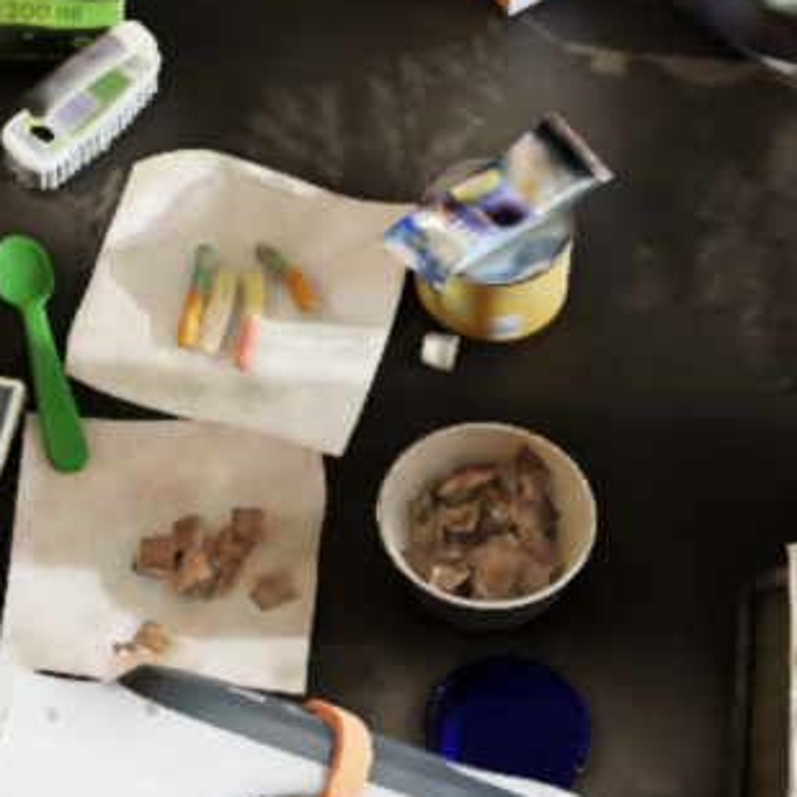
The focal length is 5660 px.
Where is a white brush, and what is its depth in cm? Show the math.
Position in the image: (83, 119)
Edge pixels: (14, 172), (152, 34)
Span in the image = sqrt((152 - 14)**2 + (172 - 34)**2) = 195 px
Real span ~ 10.9 cm
Depth = focal length * real span / span in the image = 5660 * 10.9 / 195 = 316.4 cm
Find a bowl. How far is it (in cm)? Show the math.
Position in the image: (475, 437)
Edge pixels: (411, 446), (559, 594)
Span in the image = sqrt((559 - 411)**2 + (594 - 446)**2) = 209 px
Real span ~ 11.6 cm
Depth = focal length * real span / span in the image = 5660 * 11.6 / 209 = 314.1 cm
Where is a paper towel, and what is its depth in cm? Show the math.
Position in the image: (326, 395)
Edge pixels: (98, 258), (389, 334)
Span in the image = sqrt((389 - 98)**2 + (334 - 258)**2) = 301 px
Real span ~ 16.7 cm
Depth = focal length * real span / span in the image = 5660 * 16.7 / 301 = 314.0 cm
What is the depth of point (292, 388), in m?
3.091
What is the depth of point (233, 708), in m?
2.410
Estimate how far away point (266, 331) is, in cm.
311.1
